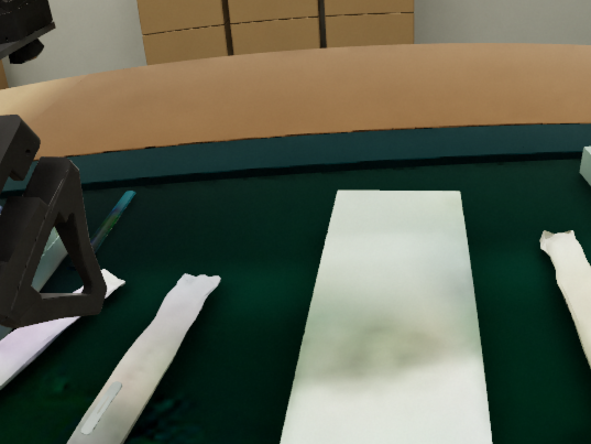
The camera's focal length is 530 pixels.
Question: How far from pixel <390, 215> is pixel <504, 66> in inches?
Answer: Just about 20.9 inches.

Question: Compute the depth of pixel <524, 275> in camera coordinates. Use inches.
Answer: The camera is 15.3 inches from pixel <524, 275>.

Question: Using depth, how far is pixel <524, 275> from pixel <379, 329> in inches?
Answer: Straight line: 5.9 inches.

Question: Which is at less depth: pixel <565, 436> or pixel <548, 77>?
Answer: Pixel <565, 436>, it seems.

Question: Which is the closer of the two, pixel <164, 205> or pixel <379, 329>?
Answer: Pixel <379, 329>, it seems.

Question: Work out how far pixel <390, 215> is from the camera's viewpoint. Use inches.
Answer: It's roughly 16.6 inches from the lens.

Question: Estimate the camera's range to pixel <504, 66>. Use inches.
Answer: That's 31.7 inches.

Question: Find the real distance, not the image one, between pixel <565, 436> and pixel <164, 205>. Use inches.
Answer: Close to 16.9 inches.

